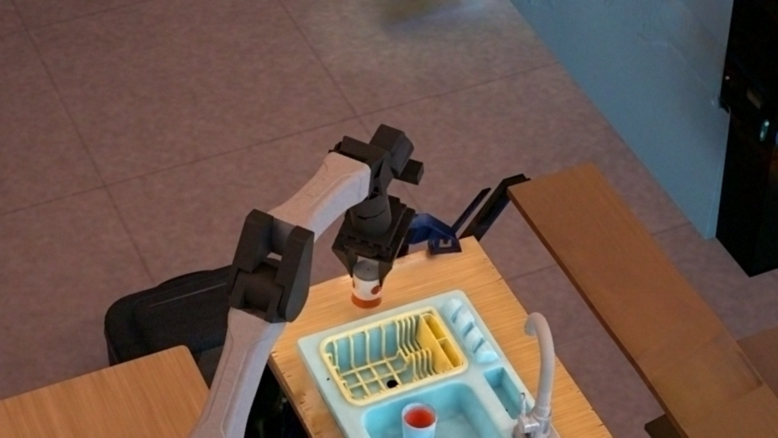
- the yellow dish rack at (445,350) estimated length: 0.19 meters.
- camera-to-yellow dish rack at (445,350) distance: 2.64 meters.
- dist the yellow dish rack at (445,350) to the cylindrical container at (362,299): 0.17 meters.
